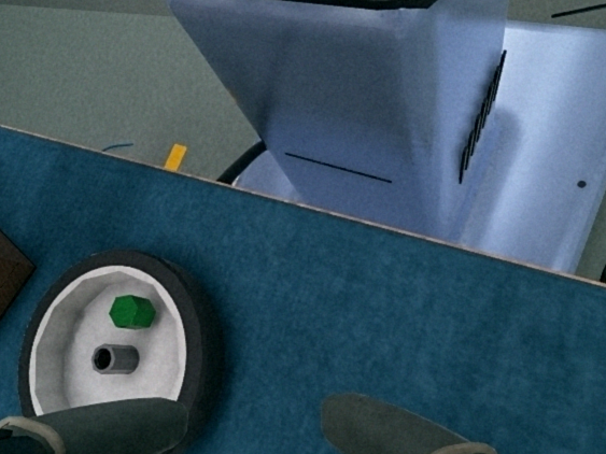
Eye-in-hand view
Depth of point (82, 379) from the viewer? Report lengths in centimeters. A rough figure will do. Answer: 28
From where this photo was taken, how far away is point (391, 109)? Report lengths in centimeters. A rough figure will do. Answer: 36
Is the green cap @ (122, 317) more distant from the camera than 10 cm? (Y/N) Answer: Y
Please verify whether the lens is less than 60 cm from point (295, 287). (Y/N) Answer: Y
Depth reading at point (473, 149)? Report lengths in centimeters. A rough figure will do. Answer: 63
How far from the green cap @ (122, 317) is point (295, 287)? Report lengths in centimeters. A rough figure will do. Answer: 11
